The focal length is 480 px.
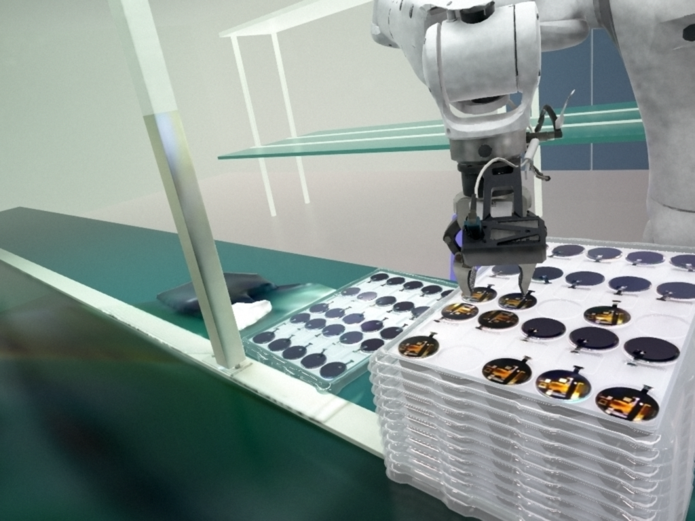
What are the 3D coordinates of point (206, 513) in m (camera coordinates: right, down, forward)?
(-0.166, 0.298, 0.571)

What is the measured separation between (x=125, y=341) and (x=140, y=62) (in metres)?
0.626

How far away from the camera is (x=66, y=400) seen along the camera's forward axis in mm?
868

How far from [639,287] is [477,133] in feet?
0.964

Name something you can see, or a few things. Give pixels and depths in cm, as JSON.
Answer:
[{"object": "dark round disc", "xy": [600, 338], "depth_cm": 48.3}, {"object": "dark round display", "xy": [620, 283], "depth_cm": 58.9}, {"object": "round circuit disc", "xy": [500, 371], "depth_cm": 46.4}, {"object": "clear tray", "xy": [333, 387], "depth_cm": 74.2}]

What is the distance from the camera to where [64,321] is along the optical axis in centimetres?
123.8

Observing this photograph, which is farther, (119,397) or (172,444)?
(119,397)

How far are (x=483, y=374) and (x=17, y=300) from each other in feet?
4.973

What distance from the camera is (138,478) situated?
2.120 feet

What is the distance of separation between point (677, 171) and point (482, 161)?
18.44 inches

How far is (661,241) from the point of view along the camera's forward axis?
79.4cm

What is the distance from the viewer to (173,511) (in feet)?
1.908

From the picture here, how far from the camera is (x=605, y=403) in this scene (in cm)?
39.9

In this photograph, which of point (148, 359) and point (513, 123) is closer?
point (513, 123)

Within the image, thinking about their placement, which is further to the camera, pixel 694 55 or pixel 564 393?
pixel 694 55

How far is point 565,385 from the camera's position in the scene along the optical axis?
428 millimetres

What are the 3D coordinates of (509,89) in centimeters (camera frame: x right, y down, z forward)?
(14.9, -15.8, 44.6)

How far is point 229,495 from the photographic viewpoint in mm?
591
